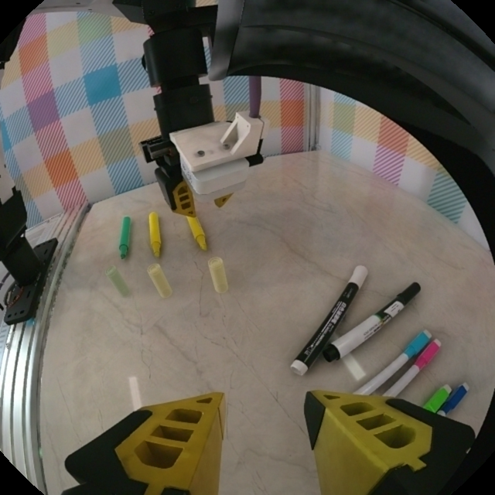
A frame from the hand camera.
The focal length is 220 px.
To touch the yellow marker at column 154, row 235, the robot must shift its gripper 147 millimetres to the left, 64 millimetres up and 236 millimetres forward.
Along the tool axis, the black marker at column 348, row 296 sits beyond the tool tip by 124 millimetres.
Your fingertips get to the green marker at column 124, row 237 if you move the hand 204 millimetres to the left, 62 millimetres up and 240 millimetres forward.
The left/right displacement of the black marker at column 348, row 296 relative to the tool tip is 93 millimetres to the right.
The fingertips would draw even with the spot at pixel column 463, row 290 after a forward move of 114 millimetres.
